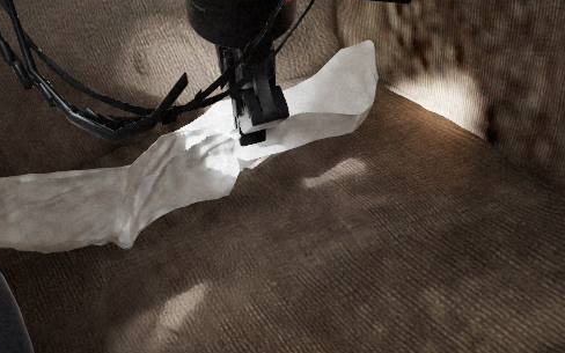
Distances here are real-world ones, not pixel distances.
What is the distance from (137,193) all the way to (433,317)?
251 millimetres

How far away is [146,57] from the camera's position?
2.792 feet

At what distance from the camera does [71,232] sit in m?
0.62

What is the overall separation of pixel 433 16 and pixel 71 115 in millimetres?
493

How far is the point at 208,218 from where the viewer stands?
2.390 feet

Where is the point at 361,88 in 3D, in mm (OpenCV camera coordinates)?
(72, -80, 716)

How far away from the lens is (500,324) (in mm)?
585

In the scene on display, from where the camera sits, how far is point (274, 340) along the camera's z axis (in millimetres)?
580

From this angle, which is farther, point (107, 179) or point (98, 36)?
point (98, 36)

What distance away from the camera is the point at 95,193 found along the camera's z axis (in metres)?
0.59

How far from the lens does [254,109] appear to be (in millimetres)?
528

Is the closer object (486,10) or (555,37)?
(555,37)

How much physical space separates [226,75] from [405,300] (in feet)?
0.87

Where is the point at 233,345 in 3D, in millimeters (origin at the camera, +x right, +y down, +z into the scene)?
(-37, 125, 586)

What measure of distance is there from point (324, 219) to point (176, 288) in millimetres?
147

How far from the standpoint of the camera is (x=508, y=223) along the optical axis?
2.288 ft

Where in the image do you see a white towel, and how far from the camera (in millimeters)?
(346, 76), 736 millimeters

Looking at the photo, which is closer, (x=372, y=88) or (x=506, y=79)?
(x=372, y=88)
